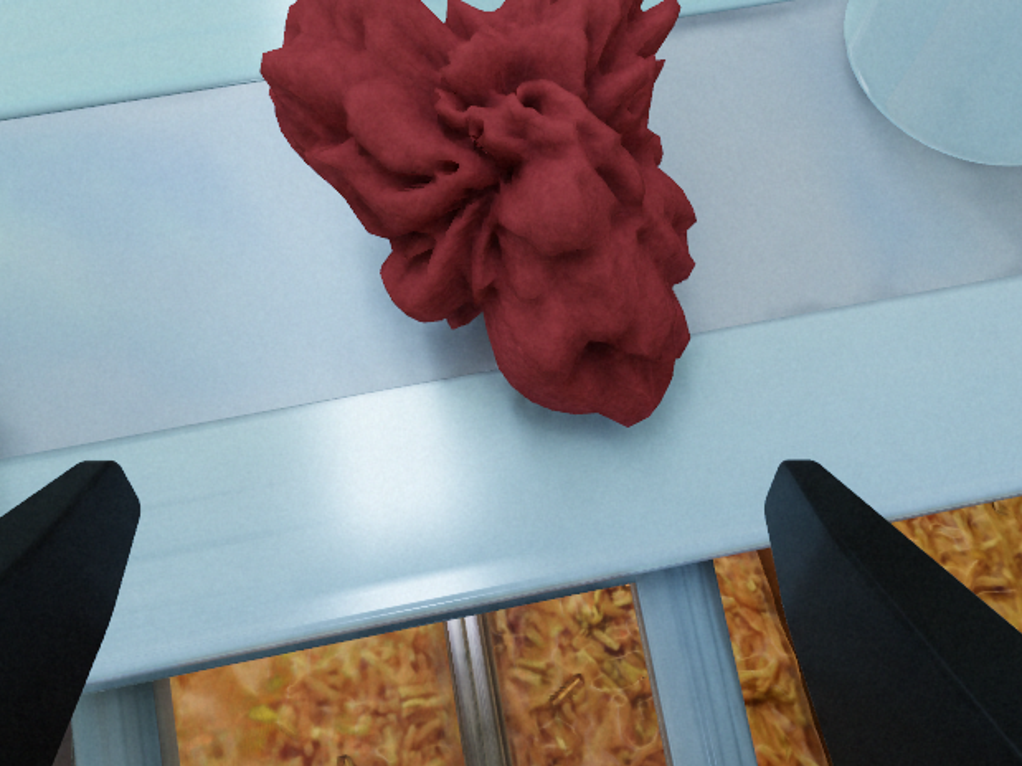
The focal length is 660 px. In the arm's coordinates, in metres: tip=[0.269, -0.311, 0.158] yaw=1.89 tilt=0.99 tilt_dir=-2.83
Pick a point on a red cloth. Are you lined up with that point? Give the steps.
Red cloth: at (393, 106)
Where the gripper would land if lowered vertically: (478, 542)
Error right in the picture: about -0.018 m
Error up in the picture: about 0.093 m
Picture right, in the arm's axes = (cos(yaw), sin(yaw)) = (cos(1.89), sin(1.89)) = (-0.314, 0.949)
Picture up, in the arm's axes = (-sin(yaw), cos(yaw)) = (-0.949, -0.314)
Move = error right * picture right + error up * picture up = -0.018 * (-0.314, 0.949) + 0.093 * (-0.949, -0.314) = (-0.083, -0.046) m
Goal = tip + move = (0.269, -0.311) + (-0.083, -0.046) = (0.186, -0.357) m
Distance to move = sqrt((-0.083)^2 + (-0.046)^2) = 0.095 m
Lined up (within 0.02 m)? 0.095 >= 0.02, so no
